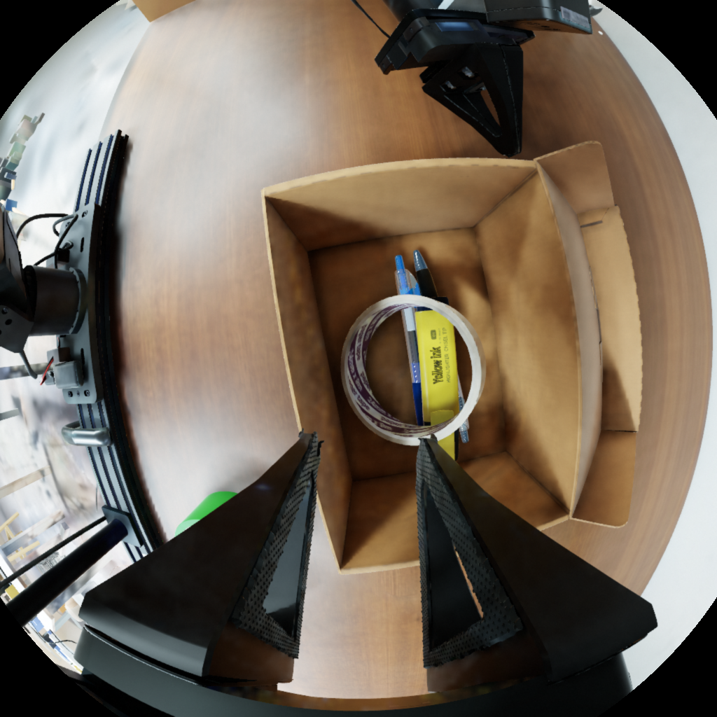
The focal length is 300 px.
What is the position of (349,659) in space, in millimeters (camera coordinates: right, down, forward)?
(-12, 413, 256)

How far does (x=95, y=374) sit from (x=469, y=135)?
39.8cm

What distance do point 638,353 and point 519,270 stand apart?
0.145 m

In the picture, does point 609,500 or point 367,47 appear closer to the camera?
point 609,500

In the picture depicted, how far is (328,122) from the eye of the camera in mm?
199

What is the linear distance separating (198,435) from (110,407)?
0.104 metres

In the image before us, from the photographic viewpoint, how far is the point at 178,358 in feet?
0.732

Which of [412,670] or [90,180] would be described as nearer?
[90,180]

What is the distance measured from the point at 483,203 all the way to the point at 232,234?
0.615 ft

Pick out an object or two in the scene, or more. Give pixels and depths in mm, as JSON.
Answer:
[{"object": "white tape roll", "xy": [363, 403], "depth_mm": 195}, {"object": "pen", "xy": [428, 283], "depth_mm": 196}, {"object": "yellow highlighter", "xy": [433, 356], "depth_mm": 188}]

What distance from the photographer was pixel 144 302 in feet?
0.721

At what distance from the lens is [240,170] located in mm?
206

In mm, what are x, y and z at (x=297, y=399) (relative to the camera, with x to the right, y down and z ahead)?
(-25, 17, 120)

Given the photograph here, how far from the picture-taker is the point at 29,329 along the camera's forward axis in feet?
0.413

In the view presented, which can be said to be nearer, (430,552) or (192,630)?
(192,630)

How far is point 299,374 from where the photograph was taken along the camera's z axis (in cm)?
13.0

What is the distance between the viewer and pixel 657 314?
0.655ft

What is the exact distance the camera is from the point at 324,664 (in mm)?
260
